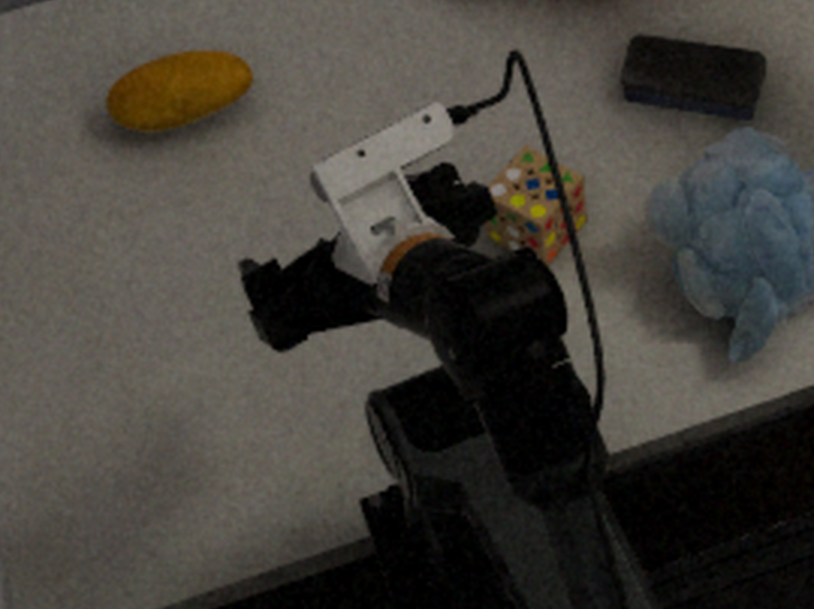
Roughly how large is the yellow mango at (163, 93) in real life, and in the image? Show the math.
Real size ≈ 11.6 cm
Edge pixels: (108, 112), (248, 66)
Apparent size = √((248 - 108)² + (112 - 66)²) = 147 px
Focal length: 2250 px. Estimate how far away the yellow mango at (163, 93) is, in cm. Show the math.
Distance = focal length × real size / apparent size = 2250 × 11.6 / 147 = 177.6 cm
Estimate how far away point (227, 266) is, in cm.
172.9
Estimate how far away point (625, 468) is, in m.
1.606
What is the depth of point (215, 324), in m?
1.693
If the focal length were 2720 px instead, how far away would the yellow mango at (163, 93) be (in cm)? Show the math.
Distance = focal length × real size / apparent size = 2720 × 11.6 / 147 = 214.6 cm
